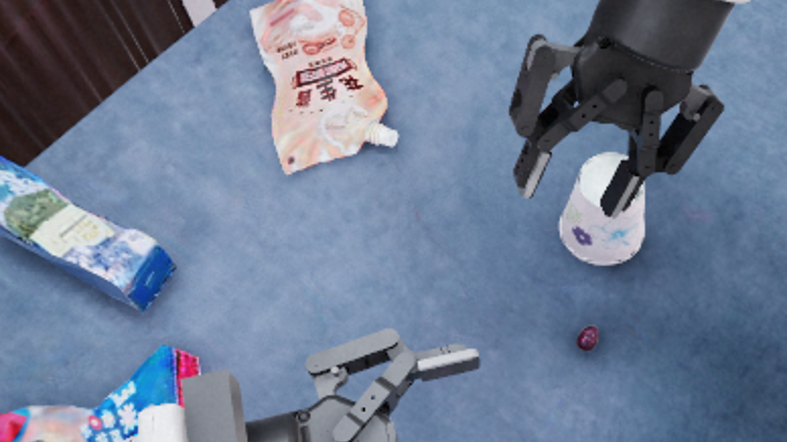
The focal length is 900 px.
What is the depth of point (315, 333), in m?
0.755
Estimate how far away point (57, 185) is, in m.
0.824
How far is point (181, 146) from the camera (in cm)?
83.5
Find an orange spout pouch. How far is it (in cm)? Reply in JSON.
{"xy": [343, 100], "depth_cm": 82.8}
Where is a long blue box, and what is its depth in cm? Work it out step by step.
Position in the image: (41, 211)
Edges: (48, 260), (79, 205)
Apparent size = sqrt((79 - 48)^2 + (260 - 205)^2) = 63 px
Physical size: about 5.5 cm
Depth = focal length * physical size / apparent size = 900 * 5.5 / 63 = 78.6 cm
